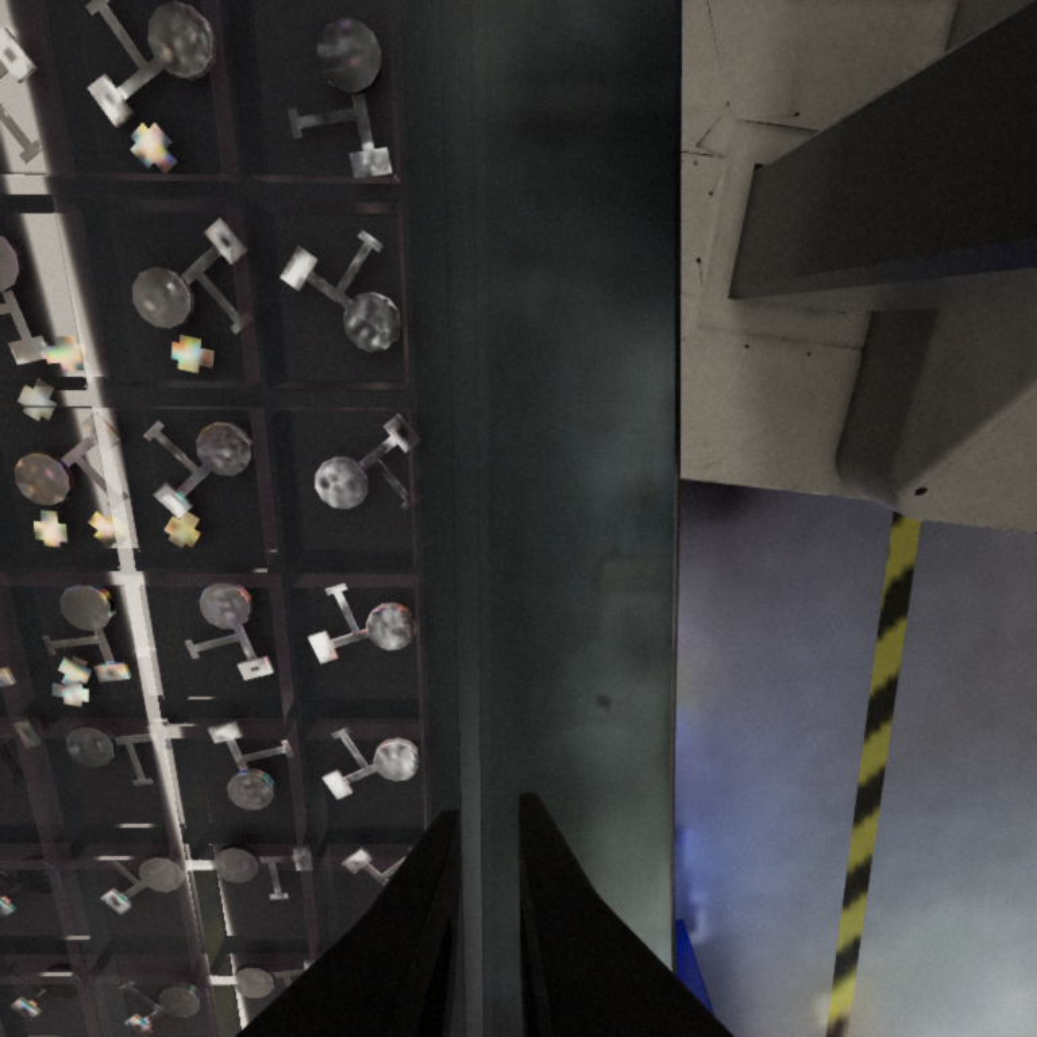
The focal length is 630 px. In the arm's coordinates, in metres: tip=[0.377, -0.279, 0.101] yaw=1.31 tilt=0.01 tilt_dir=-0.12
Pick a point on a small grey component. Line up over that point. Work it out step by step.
Small grey component: pixel (358, 68)
Spot straight below the gripper: (496, 643)
Offset right in the picture ~ -0.027 m
Offset up in the picture ~ 0.131 m
Picture right, in the arm's axes = (cos(yaw), sin(yaw)) = (cos(1.31), sin(1.31)) = (0.258, 0.966)
Picture up, in the arm's axes = (-sin(yaw), cos(yaw)) = (-0.966, 0.258)
Move = offset right * picture right + offset up * picture up = -0.027 * (0.258, 0.966) + 0.131 * (-0.966, 0.258) = (-0.134, 0.008) m
New position = tip + move = (0.377, -0.279) + (-0.134, 0.008) = (0.243, -0.271) m
Length of the move = sqrt((-0.134)**2 + 0.008**2) = 0.134 m
Lined up to begin with (within 0.02 m)? 0.134 >= 0.02, so no
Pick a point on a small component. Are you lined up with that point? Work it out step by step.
Small component: pixel (178, 50)
Spot straight below the gripper: (496, 643)
Offset right in the picture ~ -0.062 m
Offset up in the picture ~ 0.134 m
Picture right, in the arm's axes = (cos(yaw), sin(yaw)) = (cos(1.31), sin(1.31)) = (0.258, 0.966)
Picture up, in the arm's axes = (-sin(yaw), cos(yaw)) = (-0.966, 0.258)
Move = offset right * picture right + offset up * picture up = -0.062 * (0.258, 0.966) + 0.134 * (-0.966, 0.258) = (-0.145, -0.025) m
New position = tip + move = (0.377, -0.279) + (-0.145, -0.025) = (0.232, -0.304) m
Length of the move = sqrt((-0.145)**2 + (-0.025)**2) = 0.147 m
Lined up (within 0.02 m)? 0.147 >= 0.02, so no
